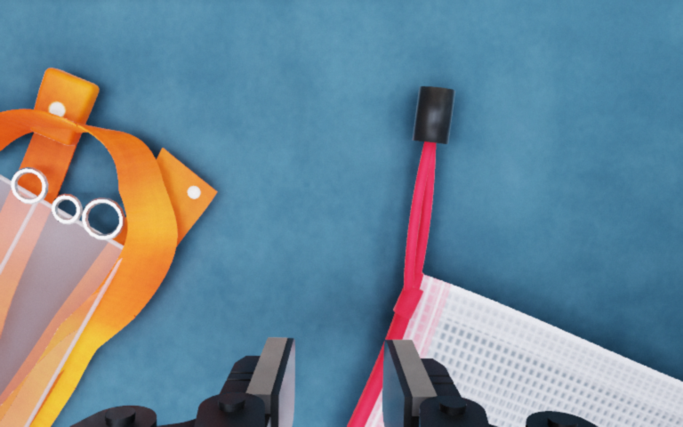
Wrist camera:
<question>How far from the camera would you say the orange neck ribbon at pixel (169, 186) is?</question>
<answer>About 19.6cm.</answer>
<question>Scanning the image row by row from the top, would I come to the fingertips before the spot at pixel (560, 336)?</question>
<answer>No.</answer>
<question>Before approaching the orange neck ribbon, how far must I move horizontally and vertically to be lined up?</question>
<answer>5.5cm left and 4.5cm up to line up with the orange neck ribbon.</answer>
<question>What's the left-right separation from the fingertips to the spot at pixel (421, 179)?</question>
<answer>Looks like 2.6cm right.</answer>
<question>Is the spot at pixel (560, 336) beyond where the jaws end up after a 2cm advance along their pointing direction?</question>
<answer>yes</answer>
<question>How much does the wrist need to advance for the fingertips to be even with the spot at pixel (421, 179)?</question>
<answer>4.8cm from the fingertips.</answer>
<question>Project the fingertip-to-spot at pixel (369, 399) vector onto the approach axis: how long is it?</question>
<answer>About 5.0cm, forward only.</answer>
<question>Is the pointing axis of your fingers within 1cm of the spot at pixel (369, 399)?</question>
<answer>no</answer>
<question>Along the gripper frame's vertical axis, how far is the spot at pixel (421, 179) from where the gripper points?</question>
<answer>Jog 4.8cm up.</answer>
